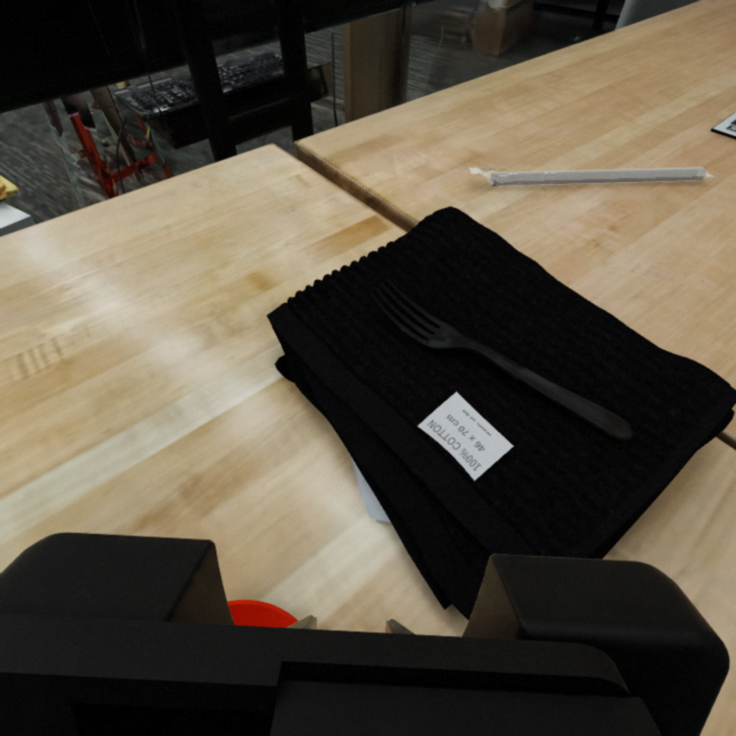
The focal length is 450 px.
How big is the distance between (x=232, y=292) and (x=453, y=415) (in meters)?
0.207

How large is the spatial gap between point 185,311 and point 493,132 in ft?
1.332

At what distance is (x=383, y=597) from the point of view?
0.709 ft

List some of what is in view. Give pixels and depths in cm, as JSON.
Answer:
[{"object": "long thin packet", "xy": [585, 178], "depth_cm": 43.9}, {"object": "black fork", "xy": [453, 340], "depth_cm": 26.6}]

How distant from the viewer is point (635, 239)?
39.4cm

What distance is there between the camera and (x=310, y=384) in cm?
26.3

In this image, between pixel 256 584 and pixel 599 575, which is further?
pixel 256 584

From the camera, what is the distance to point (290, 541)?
0.761ft

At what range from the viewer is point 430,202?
43.0cm

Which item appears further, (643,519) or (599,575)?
(643,519)

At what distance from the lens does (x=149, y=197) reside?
43.4cm

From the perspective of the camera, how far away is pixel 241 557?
0.745ft

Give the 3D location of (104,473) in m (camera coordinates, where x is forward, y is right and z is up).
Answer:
(0.255, -0.148, -0.060)

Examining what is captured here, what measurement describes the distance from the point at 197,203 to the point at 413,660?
462 mm

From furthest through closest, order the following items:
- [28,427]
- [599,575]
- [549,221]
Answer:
[549,221] > [28,427] > [599,575]

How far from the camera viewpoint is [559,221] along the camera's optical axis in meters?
0.410

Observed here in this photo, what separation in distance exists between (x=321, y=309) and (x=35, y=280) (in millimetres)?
246

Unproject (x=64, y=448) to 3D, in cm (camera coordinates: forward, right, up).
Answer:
(26.5, -17.8, -4.7)
